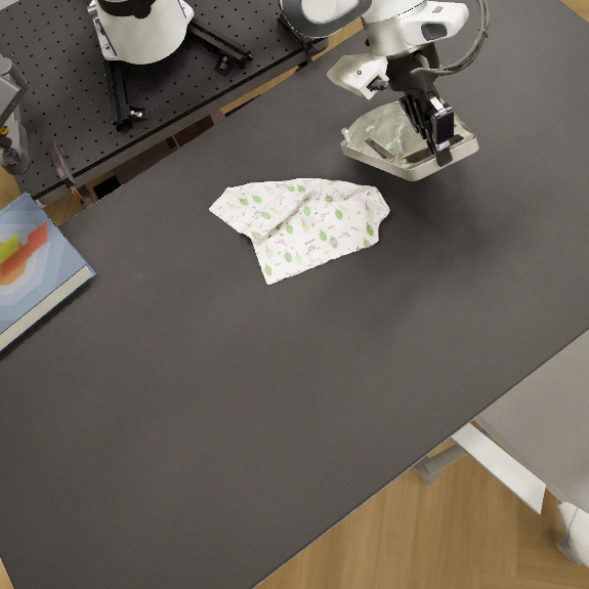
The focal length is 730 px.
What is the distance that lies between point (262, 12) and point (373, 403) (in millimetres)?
791

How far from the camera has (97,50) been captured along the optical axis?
1431 millimetres

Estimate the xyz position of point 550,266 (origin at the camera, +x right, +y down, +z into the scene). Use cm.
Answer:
(39.9, -4.3, 113.6)

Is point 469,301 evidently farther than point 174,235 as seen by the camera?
No

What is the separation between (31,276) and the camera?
1.23m

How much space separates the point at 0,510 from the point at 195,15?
3.127 ft

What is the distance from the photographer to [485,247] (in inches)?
45.90

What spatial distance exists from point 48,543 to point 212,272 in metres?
0.47

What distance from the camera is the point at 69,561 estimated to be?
1084mm

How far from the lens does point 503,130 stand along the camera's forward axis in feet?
4.08

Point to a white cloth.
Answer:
(350, 219)

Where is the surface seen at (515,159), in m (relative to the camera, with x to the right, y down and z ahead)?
(0.372, -0.227, 1.217)

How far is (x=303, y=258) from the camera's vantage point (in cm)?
120.8

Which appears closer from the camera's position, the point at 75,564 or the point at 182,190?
the point at 75,564

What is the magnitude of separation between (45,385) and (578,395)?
3.068ft

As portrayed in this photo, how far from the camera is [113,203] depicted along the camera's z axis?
4.299ft

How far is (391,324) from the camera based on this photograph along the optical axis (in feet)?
3.75

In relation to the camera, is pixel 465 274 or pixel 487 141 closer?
pixel 465 274
